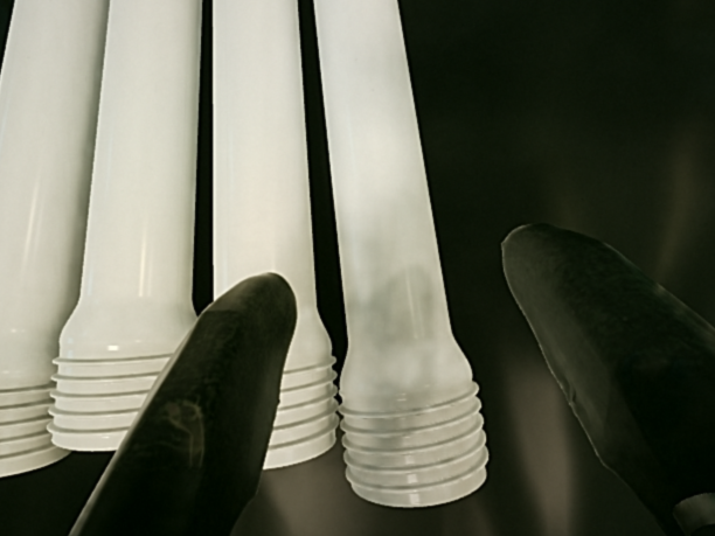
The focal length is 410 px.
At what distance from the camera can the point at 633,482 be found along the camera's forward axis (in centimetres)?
6.1

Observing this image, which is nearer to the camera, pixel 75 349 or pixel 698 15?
pixel 75 349

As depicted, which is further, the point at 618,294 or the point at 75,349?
the point at 75,349

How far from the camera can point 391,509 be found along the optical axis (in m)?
0.18

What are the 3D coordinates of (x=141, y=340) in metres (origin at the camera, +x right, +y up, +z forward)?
(-0.076, -0.025, 0.144)

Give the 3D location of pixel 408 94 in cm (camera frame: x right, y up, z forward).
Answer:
(2.0, 6.7, 15.8)

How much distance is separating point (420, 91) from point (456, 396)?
13.4 centimetres

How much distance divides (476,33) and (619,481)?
0.20m

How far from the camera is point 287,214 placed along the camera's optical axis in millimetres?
152

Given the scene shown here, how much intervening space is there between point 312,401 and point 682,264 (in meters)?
0.16

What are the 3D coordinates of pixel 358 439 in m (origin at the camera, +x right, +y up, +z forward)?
(0.000, -0.059, 0.141)

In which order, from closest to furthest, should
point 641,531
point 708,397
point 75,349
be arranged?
point 708,397 → point 75,349 → point 641,531

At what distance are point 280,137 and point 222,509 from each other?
125 mm

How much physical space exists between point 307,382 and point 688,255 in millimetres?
165

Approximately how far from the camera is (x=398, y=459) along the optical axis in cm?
13.1

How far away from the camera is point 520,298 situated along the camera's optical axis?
0.315 feet

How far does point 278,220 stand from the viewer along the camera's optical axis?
0.490ft

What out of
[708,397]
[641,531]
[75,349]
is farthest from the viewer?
[641,531]

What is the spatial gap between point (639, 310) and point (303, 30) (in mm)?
192

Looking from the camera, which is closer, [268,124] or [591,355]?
[591,355]

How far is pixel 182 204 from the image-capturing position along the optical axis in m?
0.16

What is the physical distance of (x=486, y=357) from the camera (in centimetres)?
18.0

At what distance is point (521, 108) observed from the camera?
0.19 metres
